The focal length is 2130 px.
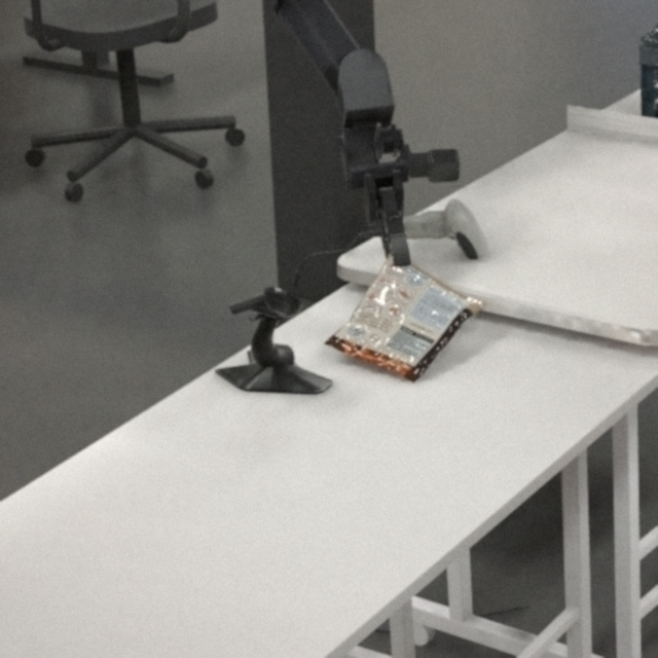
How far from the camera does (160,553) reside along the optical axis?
2646mm

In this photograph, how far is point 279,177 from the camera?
4.10m

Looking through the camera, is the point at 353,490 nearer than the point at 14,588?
No

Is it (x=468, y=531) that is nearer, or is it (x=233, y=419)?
(x=468, y=531)

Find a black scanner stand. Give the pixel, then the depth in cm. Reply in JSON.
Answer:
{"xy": [278, 373], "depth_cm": 306.1}

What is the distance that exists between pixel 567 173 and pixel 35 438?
1475 millimetres

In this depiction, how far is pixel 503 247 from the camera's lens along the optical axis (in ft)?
11.13

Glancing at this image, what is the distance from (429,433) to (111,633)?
61.2 centimetres

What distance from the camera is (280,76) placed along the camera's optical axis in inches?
157.83

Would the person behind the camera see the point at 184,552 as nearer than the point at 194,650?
No

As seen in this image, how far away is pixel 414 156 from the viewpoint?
3.30 meters

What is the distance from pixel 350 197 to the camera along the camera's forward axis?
4.07 metres

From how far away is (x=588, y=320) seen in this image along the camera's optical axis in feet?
10.20

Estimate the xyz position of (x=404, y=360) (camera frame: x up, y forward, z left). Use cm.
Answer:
(-4.5, 306.8, -10.9)

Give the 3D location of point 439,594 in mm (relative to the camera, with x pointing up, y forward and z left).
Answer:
(-485, 3882, -202)

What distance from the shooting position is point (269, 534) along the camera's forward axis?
2.67 m

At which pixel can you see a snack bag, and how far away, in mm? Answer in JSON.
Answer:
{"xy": [386, 320], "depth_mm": 3122}

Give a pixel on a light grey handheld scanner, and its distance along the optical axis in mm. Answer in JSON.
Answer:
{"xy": [461, 219], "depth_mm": 3328}

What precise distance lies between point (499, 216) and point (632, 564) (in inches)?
24.15

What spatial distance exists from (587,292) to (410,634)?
2.215ft

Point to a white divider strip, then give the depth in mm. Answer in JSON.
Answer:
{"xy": [595, 126], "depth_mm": 3863}
